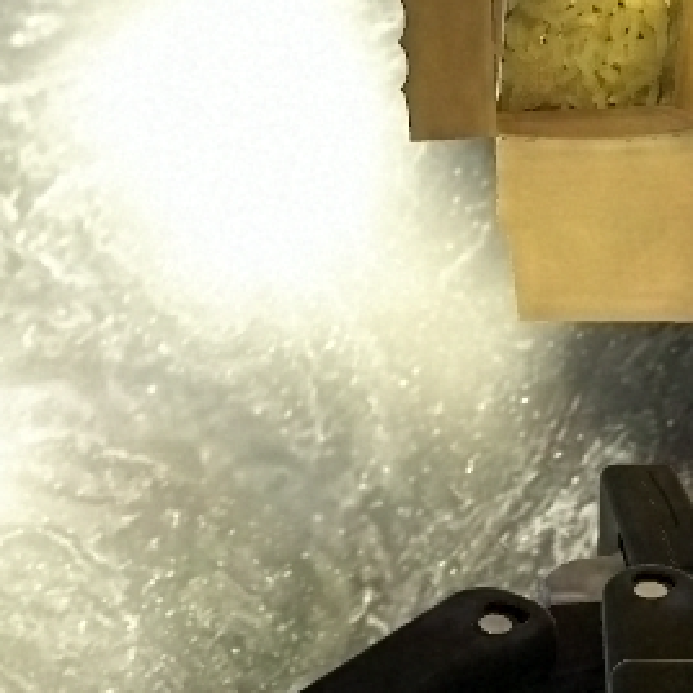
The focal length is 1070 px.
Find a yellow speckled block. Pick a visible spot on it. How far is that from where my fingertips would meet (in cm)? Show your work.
Where the fingertips would meet: pixel (632, 520), depth ≈ 17.0 cm
Yellow speckled block: pixel (526, 96), depth ≈ 24.5 cm
Forward = object depth − fingertip depth = 24.5 − 17.0 = 7.5 cm
Right of the fingertips ≈ -1.4 cm
Down from the fingertips ≈ -8.0 cm
Straight-line distance = √(forward² + right² + down²) = √(7.5² + (-1.4)² + (-8.0)²) = 11.1 cm
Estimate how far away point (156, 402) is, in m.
0.341
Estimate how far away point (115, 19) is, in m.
0.314
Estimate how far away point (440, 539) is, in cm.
35.5
